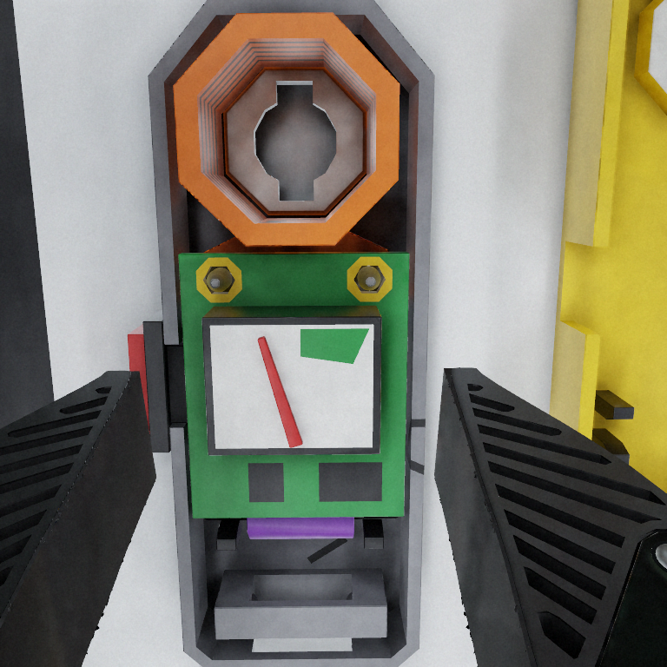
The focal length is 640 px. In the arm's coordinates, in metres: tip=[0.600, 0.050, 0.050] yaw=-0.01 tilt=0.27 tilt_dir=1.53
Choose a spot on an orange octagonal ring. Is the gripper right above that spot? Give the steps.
Orange octagonal ring: pixel (201, 80)
Where the gripper would land: (300, 374)
Offset right in the picture: about -0.023 m
Offset up in the picture: about 0.069 m
Picture right, in the arm's axes = (cos(yaw), sin(yaw)) = (cos(-0.01), sin(-0.01)) = (1.000, -0.010)
Picture up, in the arm's axes = (-sin(yaw), cos(yaw)) = (0.010, 1.000)
Move = offset right * picture right + offset up * picture up = -0.023 * (1.000, -0.010) + 0.069 * (0.010, 1.000) = (-0.022, 0.069) m
Goal = tip + move = (0.600, 0.050) + (-0.022, 0.069) = (0.578, 0.119) m
Distance to move = sqrt((-0.022)^2 + 0.069^2) = 0.072 m
Lined up (within 0.02 m)? 0.072 >= 0.02, so no
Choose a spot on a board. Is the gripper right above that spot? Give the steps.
Board: pixel (293, 419)
Where the gripper would land: (300, 374)
Offset right in the picture: about -0.002 m
Offset up in the picture: about -0.011 m
Picture right, in the arm's axes = (cos(yaw), sin(yaw)) = (cos(-0.01), sin(-0.01)) = (1.000, -0.010)
Picture up, in the arm's axes = (-sin(yaw), cos(yaw)) = (0.010, 1.000)
Move = offset right * picture right + offset up * picture up = -0.002 * (1.000, -0.010) + (-0.011) * (0.010, 1.000) = (-0.002, -0.011) m
Goal = tip + move = (0.600, 0.050) + (-0.002, -0.011) = (0.598, 0.039) m
Distance to move = sqrt((-0.002)^2 + (-0.011)^2) = 0.011 m
Lined up (within 0.02 m)? 0.011 < 0.02, so yes
